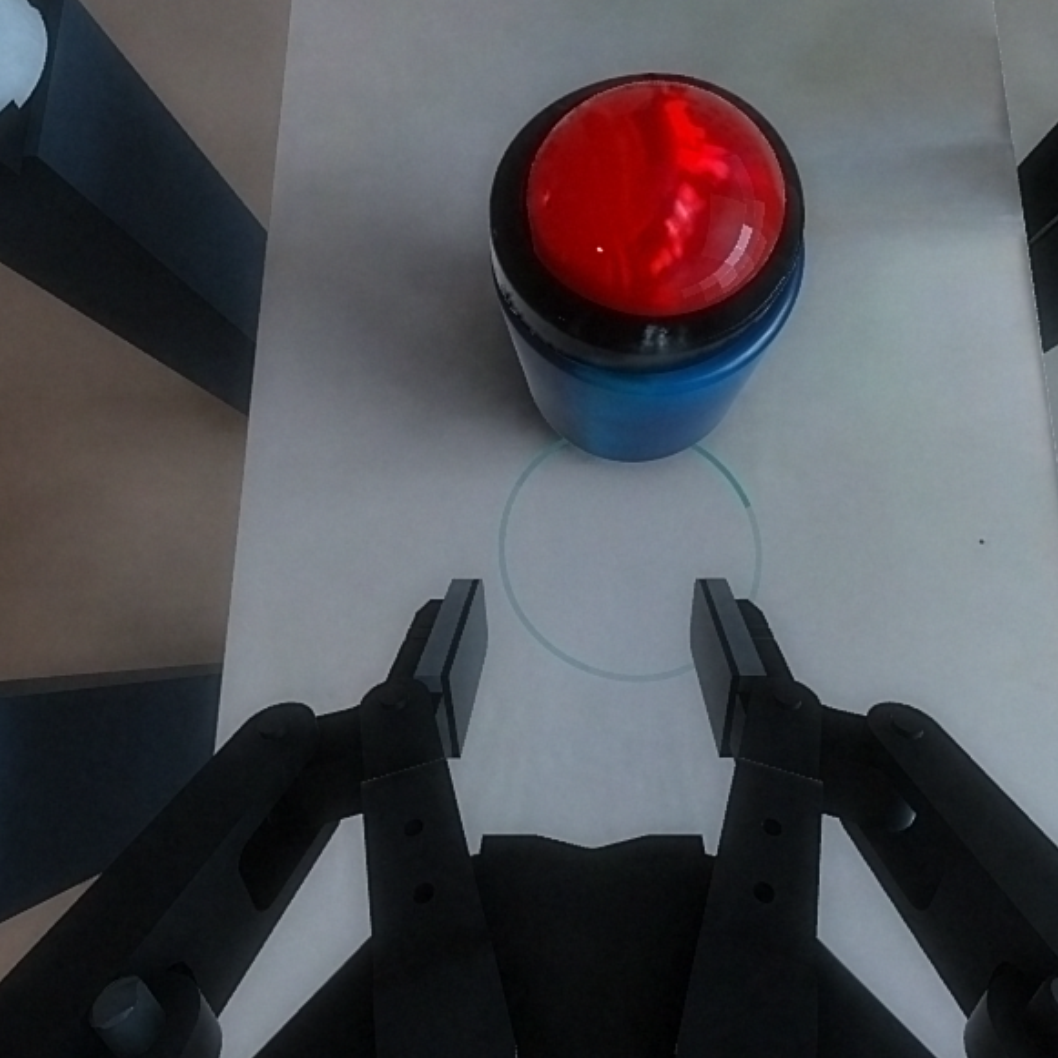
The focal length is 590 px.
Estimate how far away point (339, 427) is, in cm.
28.1
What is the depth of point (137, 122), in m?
0.487
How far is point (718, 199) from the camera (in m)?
0.164
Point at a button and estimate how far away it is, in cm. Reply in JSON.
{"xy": [596, 255], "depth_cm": 16.8}
